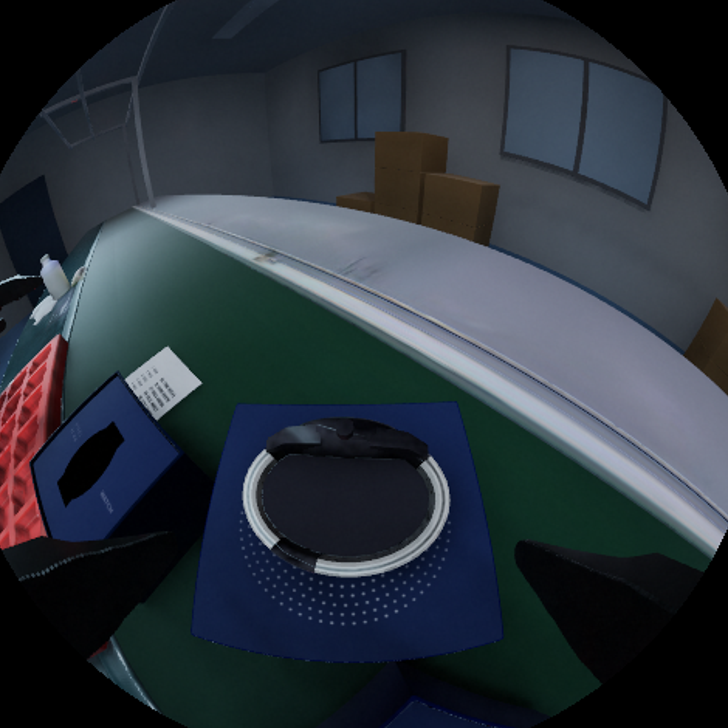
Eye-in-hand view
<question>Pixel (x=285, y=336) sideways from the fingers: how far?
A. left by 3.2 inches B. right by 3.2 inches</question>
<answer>A.</answer>
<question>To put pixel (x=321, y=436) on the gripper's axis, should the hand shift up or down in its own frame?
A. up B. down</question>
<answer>A.</answer>
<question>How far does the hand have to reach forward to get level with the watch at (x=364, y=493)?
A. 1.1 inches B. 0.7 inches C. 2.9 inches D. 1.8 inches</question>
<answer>A.</answer>
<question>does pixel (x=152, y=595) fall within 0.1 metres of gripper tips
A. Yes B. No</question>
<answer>B.</answer>
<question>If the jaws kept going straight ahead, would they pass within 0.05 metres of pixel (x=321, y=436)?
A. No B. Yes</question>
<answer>B.</answer>
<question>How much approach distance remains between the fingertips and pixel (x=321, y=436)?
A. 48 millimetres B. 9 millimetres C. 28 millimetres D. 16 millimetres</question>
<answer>C.</answer>
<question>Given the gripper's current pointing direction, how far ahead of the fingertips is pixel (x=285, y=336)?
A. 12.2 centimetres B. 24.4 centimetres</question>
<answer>B.</answer>
